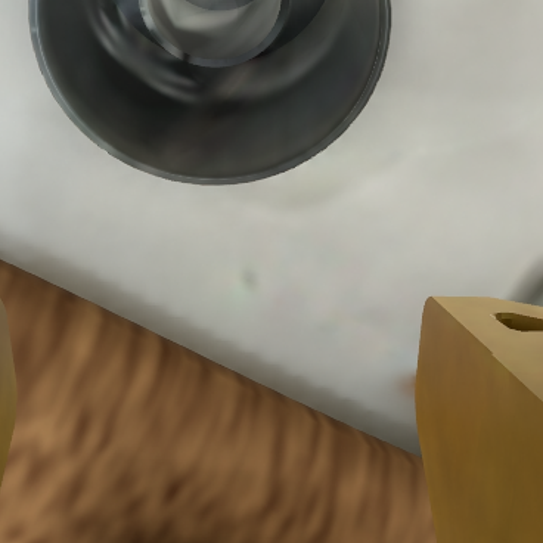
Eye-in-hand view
**Taking depth into account, what's the distance between the small dark cup at (216,0) and point (496,347)? I need it in centimeters.**
14.1 cm

**Taking depth into account, what's the distance between point (353,176) and point (81,222)? I need it in centimeters.**
6.6 cm

**Taking depth into account, what's the distance between point (170,384) and point (167,118)? I need it in centimeters.**
7.6 cm

**Taking depth into account, what's the distance between point (31,61) and point (126,437)? I need it in centimeters.**
8.9 cm

**Does point (496,347) appear deeper in the image than point (31,61)? (Y/N)**
N

**Need to know if the small dark cup at (216,0) is further from the camera than point (353,176). (Y/N)**
N

**Depth comparison between point (167,118) and point (126,437): which is farther?**
point (126,437)

**How far away does point (81,222) sit from the point where this was shot? I need it in centimeters.**
22.9 cm

